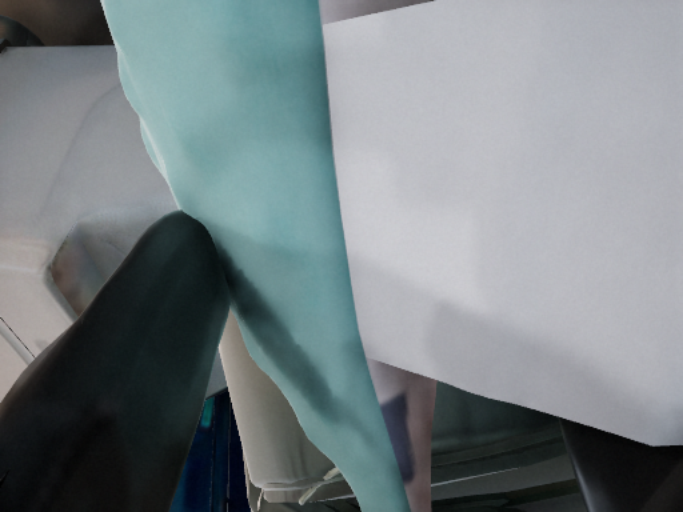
point (x=168, y=167) range from camera = 0.091 metres
point (x=198, y=275) ↔ point (x=326, y=275) distance = 0.020 metres
point (x=198, y=275) observed depth = 0.084 metres
nearest to cam (point (x=115, y=138)|point (x=106, y=374)) = point (x=106, y=374)
sensor-to-point (x=327, y=472) distance = 0.279 metres
